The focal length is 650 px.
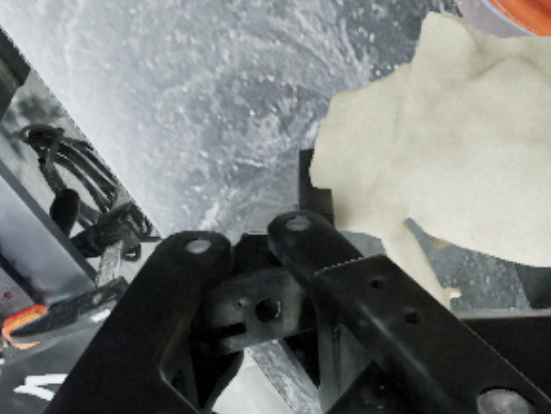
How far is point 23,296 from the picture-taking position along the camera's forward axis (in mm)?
523

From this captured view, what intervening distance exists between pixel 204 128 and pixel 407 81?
8.12 inches

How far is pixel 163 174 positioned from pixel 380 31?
0.132 m

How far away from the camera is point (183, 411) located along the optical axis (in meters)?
0.084

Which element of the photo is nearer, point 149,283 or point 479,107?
point 149,283

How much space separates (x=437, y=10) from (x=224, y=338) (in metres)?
0.237

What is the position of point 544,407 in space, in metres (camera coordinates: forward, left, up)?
(0.074, -0.030, -0.022)

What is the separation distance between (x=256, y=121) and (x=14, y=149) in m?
1.068

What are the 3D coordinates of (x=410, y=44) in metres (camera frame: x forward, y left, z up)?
(0.317, -0.067, 0.080)

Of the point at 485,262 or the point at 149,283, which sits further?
the point at 485,262

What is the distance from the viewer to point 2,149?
1.273 m

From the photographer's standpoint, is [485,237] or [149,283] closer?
[149,283]

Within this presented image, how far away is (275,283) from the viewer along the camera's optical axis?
0.397 ft

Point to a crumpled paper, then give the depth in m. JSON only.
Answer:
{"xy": [477, 105], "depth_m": 0.130}

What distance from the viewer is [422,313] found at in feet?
0.296

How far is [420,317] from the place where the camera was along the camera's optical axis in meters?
0.090

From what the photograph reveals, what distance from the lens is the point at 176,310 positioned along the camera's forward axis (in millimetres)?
102

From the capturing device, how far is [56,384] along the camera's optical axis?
0.600 meters
